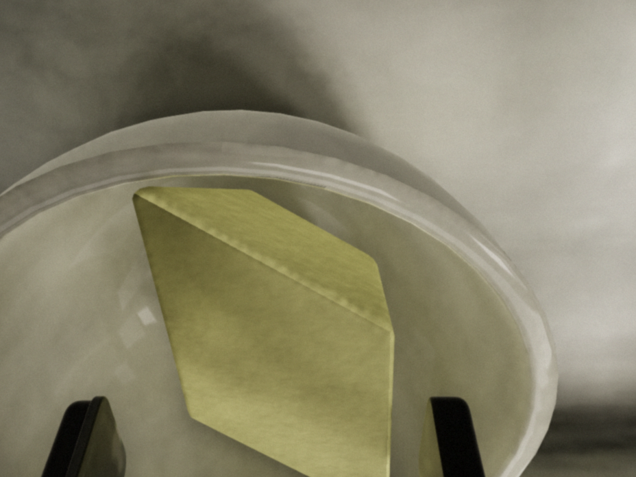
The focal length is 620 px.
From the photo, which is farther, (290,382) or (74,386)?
(74,386)

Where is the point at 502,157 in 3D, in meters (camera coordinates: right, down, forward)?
(0.042, -0.018, 0.144)

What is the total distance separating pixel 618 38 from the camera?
0.127 meters

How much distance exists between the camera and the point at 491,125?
13.9cm

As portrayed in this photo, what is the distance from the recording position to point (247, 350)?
102mm

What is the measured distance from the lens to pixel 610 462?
0.209 m

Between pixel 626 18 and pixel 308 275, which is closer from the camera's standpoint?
pixel 308 275

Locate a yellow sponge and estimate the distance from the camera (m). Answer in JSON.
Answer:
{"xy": [251, 317], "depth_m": 0.094}

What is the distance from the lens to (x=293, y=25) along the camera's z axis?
125 mm

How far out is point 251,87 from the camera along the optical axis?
0.436 feet

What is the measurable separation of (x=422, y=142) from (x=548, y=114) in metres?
0.028

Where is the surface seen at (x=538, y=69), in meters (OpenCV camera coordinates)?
(0.046, -0.035, 0.131)

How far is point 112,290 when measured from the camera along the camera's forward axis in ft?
0.482

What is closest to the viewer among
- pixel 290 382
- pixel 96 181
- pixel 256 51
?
pixel 96 181

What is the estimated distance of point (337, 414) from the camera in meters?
0.108

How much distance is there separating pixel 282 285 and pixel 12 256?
2.27 inches

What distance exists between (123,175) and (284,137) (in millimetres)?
22

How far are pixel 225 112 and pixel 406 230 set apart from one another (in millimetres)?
50
